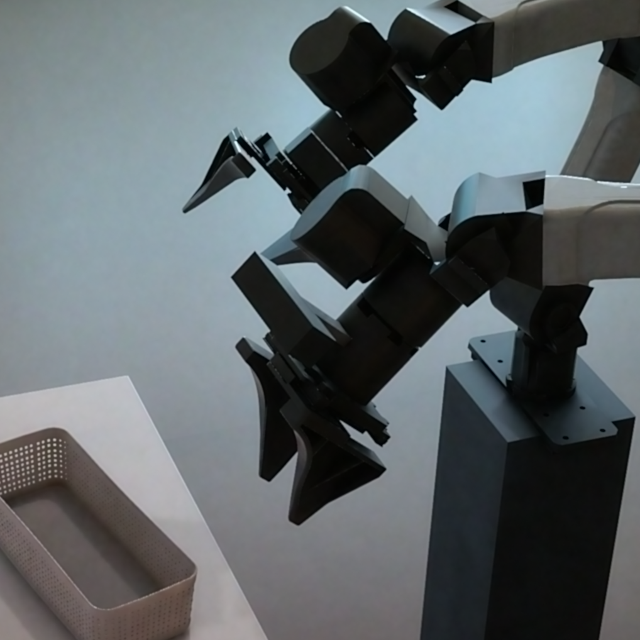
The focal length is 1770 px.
[request] Could you figure out which of the surface at (605, 585) and the surface at (127, 546) is farther away? Answer in JSON.
[reply] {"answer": "surface at (605, 585)"}
[request] Could you figure out which of the surface at (243, 398) and the grey plastic basket near (46, 535) is farther away? Answer in JSON.
[reply] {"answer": "surface at (243, 398)"}
[request] Could you figure out which of the surface at (268, 396) and the surface at (342, 581) is farther away? Answer in JSON.
[reply] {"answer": "surface at (342, 581)"}
